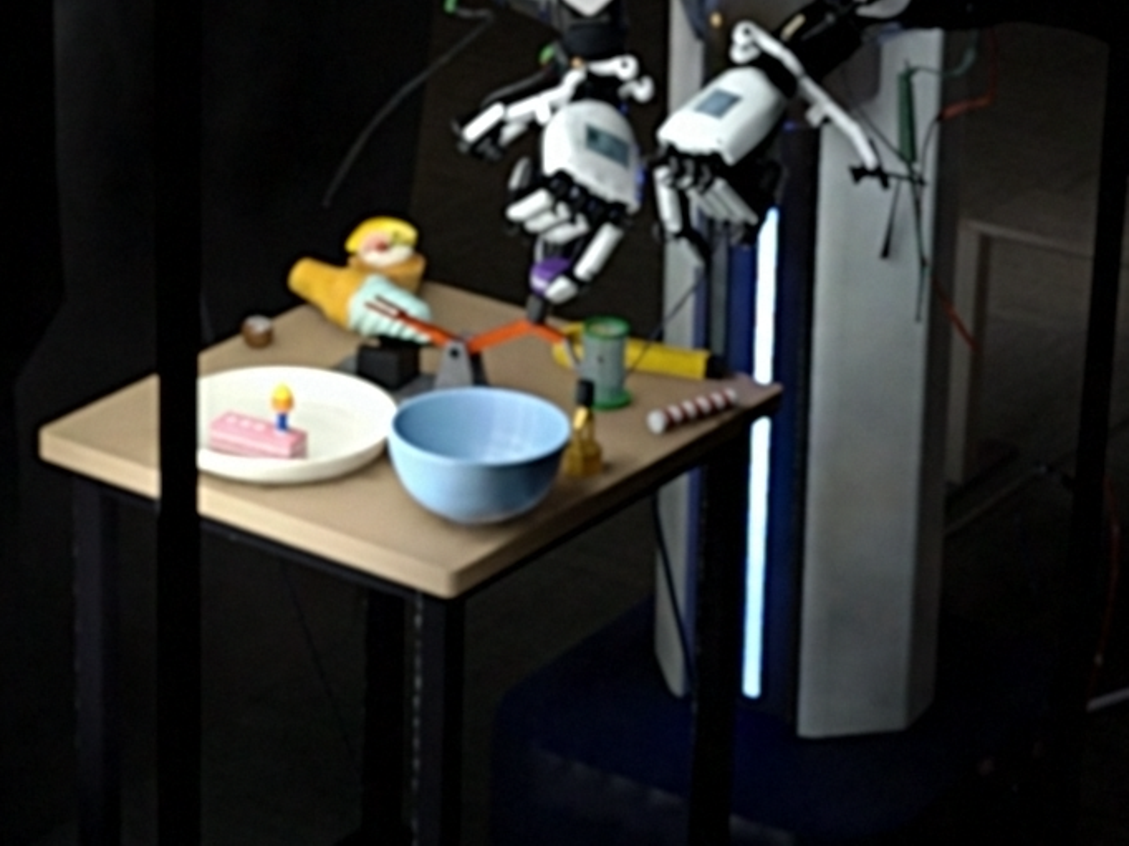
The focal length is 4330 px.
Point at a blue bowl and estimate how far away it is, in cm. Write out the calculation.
Location: (504, 454)
Opposite edges: (393, 456), (564, 456)
Span in pixels = 564 - 393 = 171 px
True span: about 13.7 cm
Distance = focal length * true span / span in pixels = 4330 * 13.7 / 171 = 346.9 cm
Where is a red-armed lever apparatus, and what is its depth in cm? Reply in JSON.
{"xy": [399, 361], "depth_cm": 371.2}
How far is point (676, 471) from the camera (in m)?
3.660
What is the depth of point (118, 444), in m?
3.648
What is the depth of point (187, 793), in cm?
224.9
